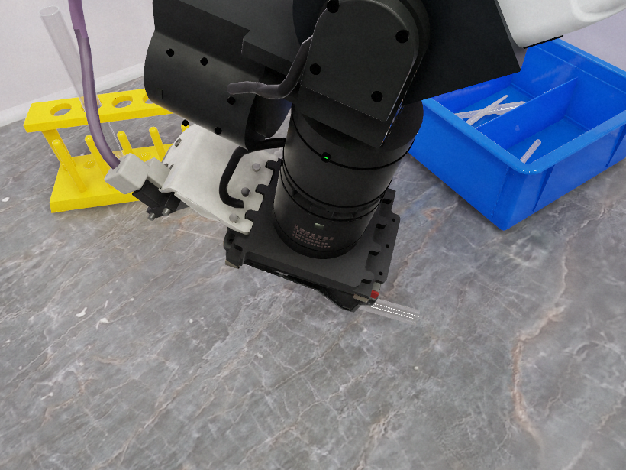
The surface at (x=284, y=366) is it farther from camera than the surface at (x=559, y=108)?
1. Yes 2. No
2
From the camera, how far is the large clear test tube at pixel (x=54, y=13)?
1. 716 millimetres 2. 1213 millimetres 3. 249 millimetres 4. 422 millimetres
4
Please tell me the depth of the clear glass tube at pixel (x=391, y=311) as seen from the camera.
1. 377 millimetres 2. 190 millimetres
1
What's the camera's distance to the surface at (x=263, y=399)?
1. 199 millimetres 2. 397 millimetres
2
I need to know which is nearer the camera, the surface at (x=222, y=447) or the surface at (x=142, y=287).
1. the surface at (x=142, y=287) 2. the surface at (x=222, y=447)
2
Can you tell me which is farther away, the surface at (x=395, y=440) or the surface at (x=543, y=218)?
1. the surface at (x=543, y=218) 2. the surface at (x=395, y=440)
1
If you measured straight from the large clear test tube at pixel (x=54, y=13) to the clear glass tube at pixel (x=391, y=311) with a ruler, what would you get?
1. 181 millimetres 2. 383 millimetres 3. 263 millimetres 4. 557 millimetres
2
